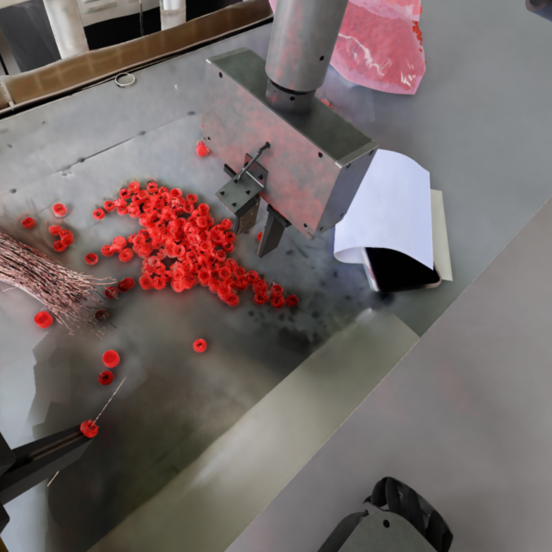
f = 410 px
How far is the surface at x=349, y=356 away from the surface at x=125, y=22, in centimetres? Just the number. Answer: 95.1
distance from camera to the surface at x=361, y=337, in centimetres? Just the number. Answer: 44.7
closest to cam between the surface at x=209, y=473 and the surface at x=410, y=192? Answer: surface at x=209, y=473
